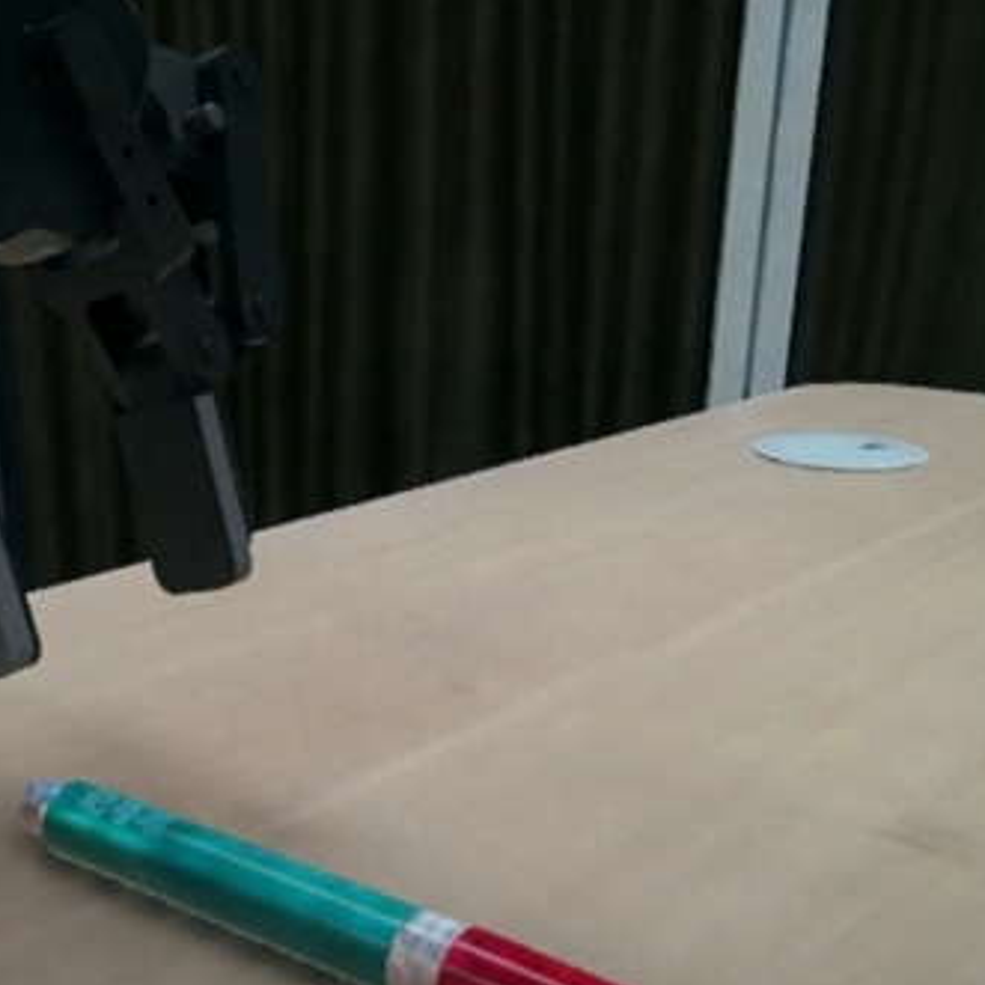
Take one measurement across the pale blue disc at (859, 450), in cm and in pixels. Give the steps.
Real size: about 7.0 cm
Edge pixels: (761, 450), (919, 450)
Apparent size = 919 - 761 = 158 px
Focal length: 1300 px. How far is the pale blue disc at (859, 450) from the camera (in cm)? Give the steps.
Distance from the camera = focal length * real size / apparent size = 1300 * 7.0 / 158 = 57.6 cm
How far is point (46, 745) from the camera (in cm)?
32.1
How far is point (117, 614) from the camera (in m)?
0.41
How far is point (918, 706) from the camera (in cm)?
33.2
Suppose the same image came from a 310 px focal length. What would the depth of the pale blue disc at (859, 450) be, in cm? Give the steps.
Distance from the camera = focal length * real size / apparent size = 310 * 7.0 / 158 = 13.7 cm
